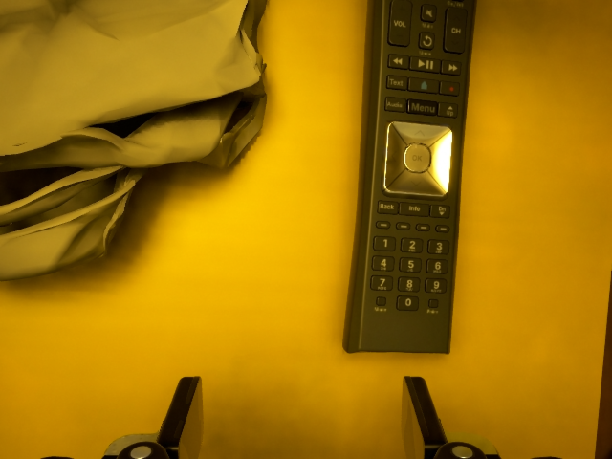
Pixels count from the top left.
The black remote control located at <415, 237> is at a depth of 30.3 cm.
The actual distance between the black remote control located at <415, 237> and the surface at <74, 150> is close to 15.9 cm.
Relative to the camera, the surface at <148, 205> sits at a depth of 30.2 cm.
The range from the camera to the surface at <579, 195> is 34.6 cm.
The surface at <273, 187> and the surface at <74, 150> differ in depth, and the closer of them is the surface at <74, 150>.
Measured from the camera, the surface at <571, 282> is 34.7 cm away.
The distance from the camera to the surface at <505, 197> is 33.7 cm.
